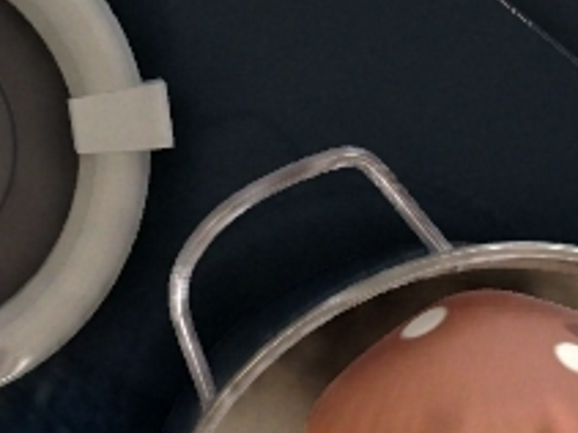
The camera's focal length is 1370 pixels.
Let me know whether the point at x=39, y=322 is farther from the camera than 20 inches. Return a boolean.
false
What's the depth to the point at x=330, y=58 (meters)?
It's about 0.212 meters away.
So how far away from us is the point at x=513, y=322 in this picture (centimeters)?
Around 17.7 centimeters.
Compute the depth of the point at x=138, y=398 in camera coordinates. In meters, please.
0.214 meters.
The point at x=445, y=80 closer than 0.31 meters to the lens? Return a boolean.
true
